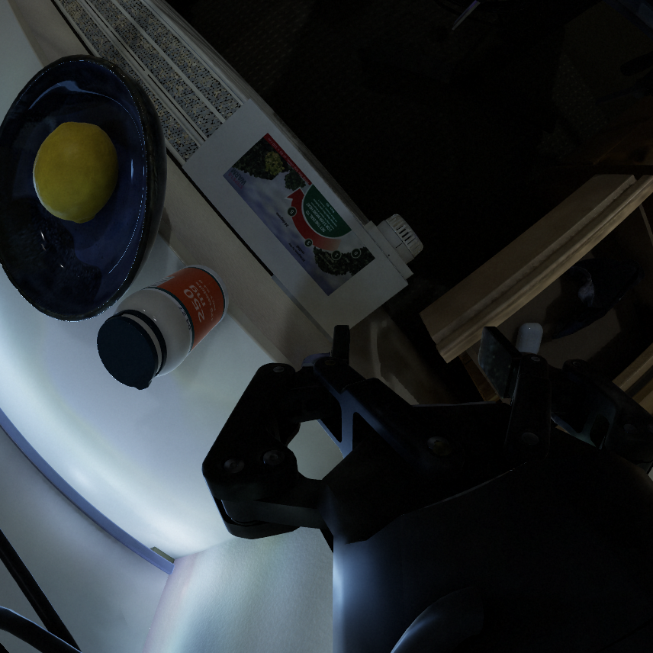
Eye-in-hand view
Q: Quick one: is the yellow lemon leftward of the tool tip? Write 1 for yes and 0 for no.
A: 1
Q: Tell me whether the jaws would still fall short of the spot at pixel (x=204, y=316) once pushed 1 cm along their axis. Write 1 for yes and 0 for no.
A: 1
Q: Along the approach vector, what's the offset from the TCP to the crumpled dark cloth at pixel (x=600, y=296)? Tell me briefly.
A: Estimated 23.1 cm.
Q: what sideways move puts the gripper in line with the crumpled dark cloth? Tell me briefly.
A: Just about 33.3 cm right.
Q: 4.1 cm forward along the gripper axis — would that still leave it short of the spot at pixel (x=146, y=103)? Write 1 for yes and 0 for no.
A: 0
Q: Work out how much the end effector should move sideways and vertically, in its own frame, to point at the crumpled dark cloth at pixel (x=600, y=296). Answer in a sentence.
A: It's 33.3 cm right and 4.8 cm down in the gripper's frame.
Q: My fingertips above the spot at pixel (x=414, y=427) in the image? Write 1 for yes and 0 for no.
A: 1.
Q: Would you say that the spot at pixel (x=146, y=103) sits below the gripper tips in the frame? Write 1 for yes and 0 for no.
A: 0.
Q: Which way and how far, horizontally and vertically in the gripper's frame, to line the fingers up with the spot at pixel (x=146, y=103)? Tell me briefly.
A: Go 15.3 cm left and 13.9 cm up.
